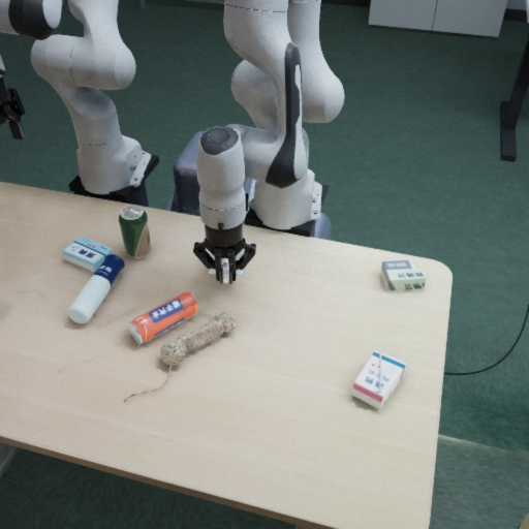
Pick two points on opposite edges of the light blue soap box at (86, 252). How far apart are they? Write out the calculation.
True size ≈ 6.9 cm
Edges: (81, 266), (92, 240)
Apparent size = √((92 - 81)² + (266 - 240)²) = 28 px
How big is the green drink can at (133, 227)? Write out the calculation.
True size ≈ 12.2 cm
Edges: (130, 205), (139, 257)
Apparent size = √((139 - 130)² + (257 - 205)²) = 53 px
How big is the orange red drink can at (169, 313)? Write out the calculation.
True size ≈ 15.0 cm
Edges: (132, 334), (196, 299)
Apparent size = √((196 - 132)² + (334 - 299)²) = 73 px
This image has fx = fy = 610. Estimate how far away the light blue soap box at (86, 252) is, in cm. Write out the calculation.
Depth = focal length × true size / apparent size = 610 × 6.9 / 28 = 150.3 cm
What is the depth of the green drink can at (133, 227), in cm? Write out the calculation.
Depth = focal length × true size / apparent size = 610 × 12.2 / 53 = 140.4 cm
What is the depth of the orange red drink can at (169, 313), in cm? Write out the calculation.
Depth = focal length × true size / apparent size = 610 × 15.0 / 73 = 125.3 cm
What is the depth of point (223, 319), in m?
1.249
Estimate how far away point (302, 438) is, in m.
1.085
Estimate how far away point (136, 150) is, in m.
1.673
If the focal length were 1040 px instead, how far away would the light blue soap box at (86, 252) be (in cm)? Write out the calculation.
Depth = focal length × true size / apparent size = 1040 × 6.9 / 28 = 256.3 cm
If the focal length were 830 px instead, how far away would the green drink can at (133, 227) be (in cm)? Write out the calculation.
Depth = focal length × true size / apparent size = 830 × 12.2 / 53 = 191.1 cm
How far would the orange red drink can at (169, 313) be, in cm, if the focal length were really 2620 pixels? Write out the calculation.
Depth = focal length × true size / apparent size = 2620 × 15.0 / 73 = 538.4 cm
